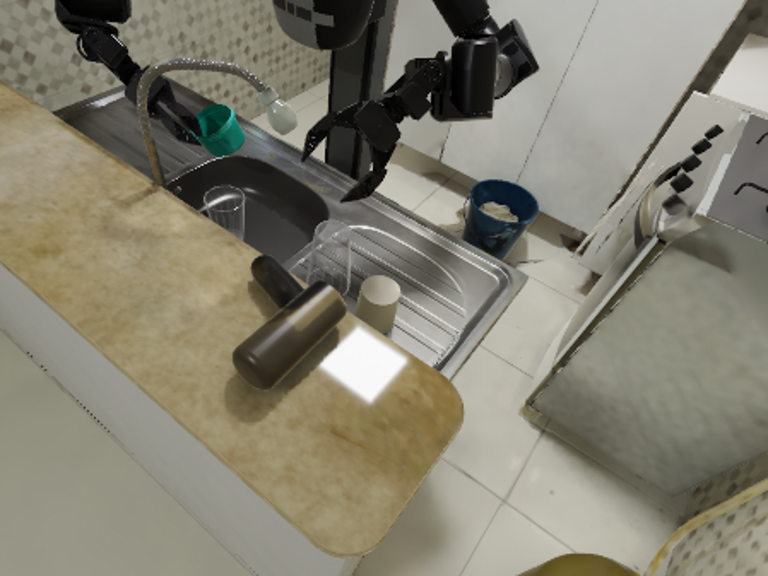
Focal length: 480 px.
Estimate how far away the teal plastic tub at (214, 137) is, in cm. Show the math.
Physical size ~ 9.3 cm
Opposite edges: (203, 145), (234, 115)
Apparent size = sqrt((234 - 203)**2 + (145 - 115)**2) = 43 px
Depth = focal length * physical size / apparent size = 480 * 9.3 / 43 = 103.8 cm
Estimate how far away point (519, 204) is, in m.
2.208
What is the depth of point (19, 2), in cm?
163.7
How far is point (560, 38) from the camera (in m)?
1.782
